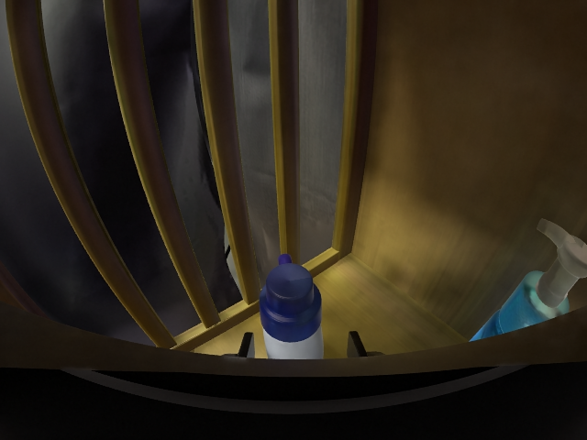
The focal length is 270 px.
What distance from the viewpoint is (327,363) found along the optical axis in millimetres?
20

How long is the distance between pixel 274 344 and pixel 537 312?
162mm

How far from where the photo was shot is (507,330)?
0.13 m

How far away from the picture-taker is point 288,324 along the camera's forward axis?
0.457 ft

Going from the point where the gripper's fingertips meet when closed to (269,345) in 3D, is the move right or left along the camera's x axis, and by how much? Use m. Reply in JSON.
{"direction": "left", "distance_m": 0.021}

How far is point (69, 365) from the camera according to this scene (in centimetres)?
1.0

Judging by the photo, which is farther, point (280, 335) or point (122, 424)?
point (280, 335)

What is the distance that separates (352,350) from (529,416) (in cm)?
15.9

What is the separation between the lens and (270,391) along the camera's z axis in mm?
24

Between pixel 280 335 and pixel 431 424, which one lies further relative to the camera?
pixel 280 335

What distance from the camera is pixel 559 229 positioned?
0.10 meters

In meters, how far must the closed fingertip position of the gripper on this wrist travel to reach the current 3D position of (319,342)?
0.04

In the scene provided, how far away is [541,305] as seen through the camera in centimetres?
10.9

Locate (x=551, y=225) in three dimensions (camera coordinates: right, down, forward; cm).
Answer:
(15.0, 0.3, 10.7)

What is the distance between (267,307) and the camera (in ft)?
0.48

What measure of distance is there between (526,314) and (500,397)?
15.6 centimetres

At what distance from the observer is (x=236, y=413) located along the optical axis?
20 mm

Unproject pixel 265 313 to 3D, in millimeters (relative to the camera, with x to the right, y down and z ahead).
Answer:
(-16, 52, 144)

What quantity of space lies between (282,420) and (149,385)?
0.050 feet

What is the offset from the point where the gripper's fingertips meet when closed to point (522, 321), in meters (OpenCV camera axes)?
(0.136, -0.026, -0.072)

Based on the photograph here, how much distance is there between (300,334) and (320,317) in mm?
17

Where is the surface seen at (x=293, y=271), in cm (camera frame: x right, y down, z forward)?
(0.0, 2.9, 14.8)

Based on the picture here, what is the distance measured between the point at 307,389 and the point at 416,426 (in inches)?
0.48
